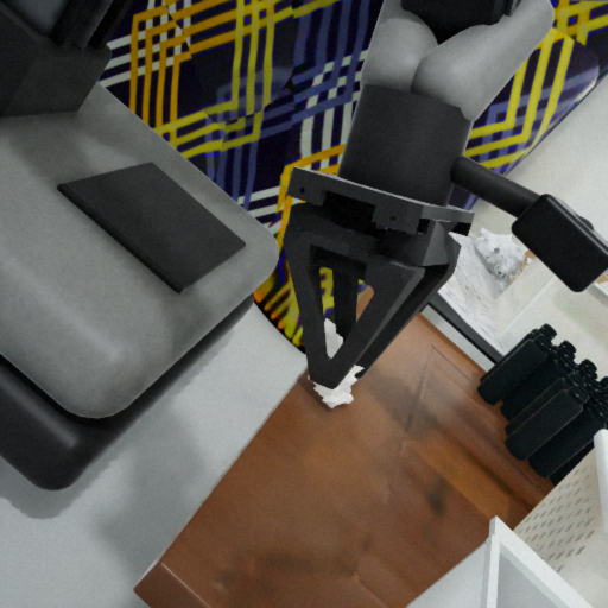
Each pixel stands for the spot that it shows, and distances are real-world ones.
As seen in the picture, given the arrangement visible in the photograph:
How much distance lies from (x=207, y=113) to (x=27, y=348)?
718 millimetres

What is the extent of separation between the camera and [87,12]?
685 millimetres

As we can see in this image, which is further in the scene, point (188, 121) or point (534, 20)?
point (188, 121)

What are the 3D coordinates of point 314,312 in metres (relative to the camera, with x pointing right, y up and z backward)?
(0.005, -0.004, -0.358)

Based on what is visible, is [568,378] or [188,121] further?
[188,121]

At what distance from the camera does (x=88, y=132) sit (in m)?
0.81

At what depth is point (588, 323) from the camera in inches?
24.28

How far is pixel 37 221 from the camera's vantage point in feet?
1.99

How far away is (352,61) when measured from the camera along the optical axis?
41.86 inches

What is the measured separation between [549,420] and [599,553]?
0.20m

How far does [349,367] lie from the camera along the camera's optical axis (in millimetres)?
358

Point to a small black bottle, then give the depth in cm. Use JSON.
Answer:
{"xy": [569, 405], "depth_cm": 48.0}

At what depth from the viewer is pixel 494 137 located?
3.445 feet

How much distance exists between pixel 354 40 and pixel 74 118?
1.463 feet

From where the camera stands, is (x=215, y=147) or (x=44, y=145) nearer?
(x=44, y=145)

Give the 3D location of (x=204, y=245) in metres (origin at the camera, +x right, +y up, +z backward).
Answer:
(-0.105, 0.062, -0.771)

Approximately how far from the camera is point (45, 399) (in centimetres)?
58.6

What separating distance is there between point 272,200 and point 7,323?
2.140ft
